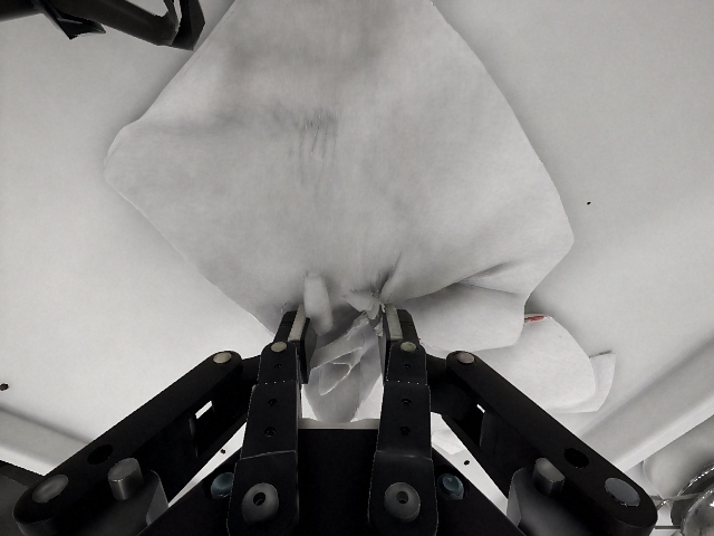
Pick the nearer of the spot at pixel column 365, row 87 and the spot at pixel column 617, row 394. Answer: the spot at pixel column 365, row 87
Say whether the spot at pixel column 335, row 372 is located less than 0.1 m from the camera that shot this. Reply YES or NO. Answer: NO
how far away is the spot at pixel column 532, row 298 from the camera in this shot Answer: 0.190 m
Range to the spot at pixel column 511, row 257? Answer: 0.144 m
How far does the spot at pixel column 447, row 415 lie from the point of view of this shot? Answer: 0.113 m
